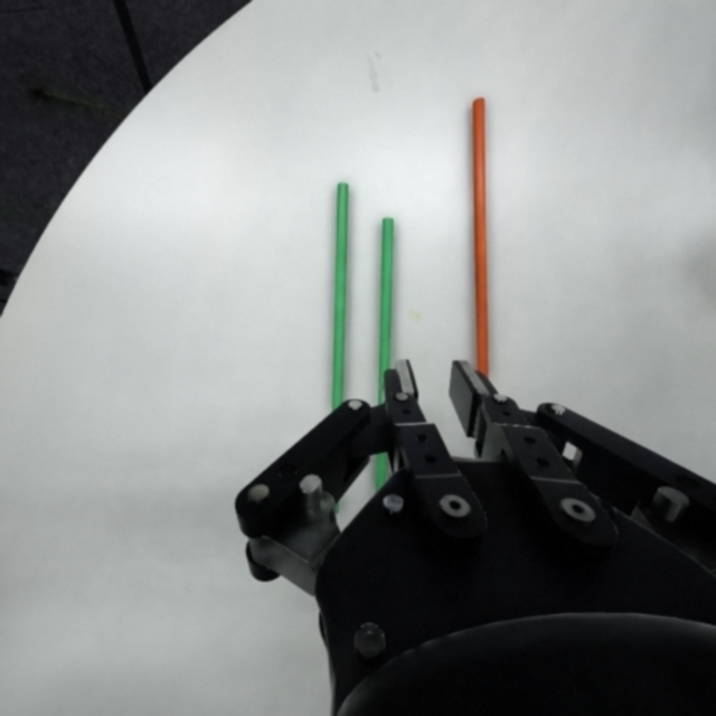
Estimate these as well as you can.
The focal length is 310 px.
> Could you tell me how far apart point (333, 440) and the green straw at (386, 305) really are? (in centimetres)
Around 14.5 cm.
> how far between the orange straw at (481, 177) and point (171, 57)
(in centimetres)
Around 116.6 cm.
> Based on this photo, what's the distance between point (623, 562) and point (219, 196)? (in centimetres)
Around 27.6 cm.
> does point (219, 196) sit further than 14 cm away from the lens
Yes.
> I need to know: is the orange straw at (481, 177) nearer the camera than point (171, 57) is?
Yes.
